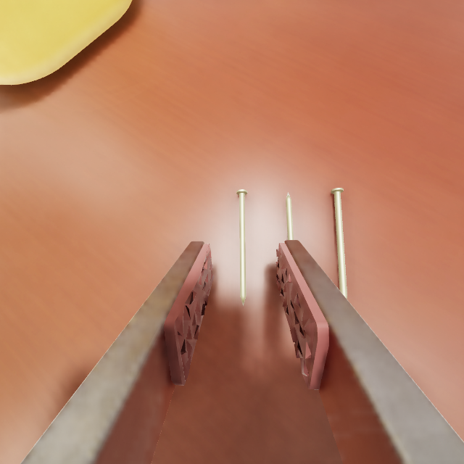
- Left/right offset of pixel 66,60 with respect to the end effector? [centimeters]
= left by 12.9
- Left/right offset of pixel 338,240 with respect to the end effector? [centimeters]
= right by 4.8
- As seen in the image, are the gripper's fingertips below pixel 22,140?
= yes
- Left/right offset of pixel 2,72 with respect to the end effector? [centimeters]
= left by 15.9
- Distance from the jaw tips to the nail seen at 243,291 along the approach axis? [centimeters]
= 1.3
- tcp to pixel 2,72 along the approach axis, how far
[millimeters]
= 77
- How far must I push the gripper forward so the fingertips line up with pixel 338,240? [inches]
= 1.1
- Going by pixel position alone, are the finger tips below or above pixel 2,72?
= below
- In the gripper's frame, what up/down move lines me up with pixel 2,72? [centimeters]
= up by 9.2
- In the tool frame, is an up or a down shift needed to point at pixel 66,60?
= up
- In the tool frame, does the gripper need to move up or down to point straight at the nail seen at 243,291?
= down
